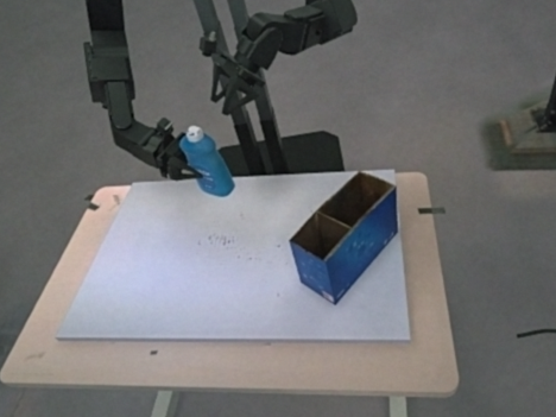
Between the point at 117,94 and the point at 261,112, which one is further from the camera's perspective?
the point at 261,112

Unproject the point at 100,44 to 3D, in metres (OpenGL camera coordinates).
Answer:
(-0.453, 0.420, -1.186)

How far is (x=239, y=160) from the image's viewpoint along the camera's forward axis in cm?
203.1

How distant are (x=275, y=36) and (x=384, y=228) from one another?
47.6cm

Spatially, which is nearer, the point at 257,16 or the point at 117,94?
the point at 257,16

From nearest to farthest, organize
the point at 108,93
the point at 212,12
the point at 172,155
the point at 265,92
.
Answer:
the point at 172,155, the point at 108,93, the point at 212,12, the point at 265,92

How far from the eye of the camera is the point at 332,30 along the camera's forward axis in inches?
39.86

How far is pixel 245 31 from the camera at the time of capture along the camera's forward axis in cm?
90.9

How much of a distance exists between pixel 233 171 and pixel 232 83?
3.683 feet

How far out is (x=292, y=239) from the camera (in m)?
0.93

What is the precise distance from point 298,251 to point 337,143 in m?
1.14

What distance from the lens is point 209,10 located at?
1.32 meters

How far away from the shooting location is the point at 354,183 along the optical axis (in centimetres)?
102.6

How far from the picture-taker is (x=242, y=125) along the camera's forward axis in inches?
63.61

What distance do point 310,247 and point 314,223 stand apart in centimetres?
6.2

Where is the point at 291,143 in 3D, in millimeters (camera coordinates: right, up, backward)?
(63, 296, -2043)

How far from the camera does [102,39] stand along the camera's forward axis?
1.20 metres
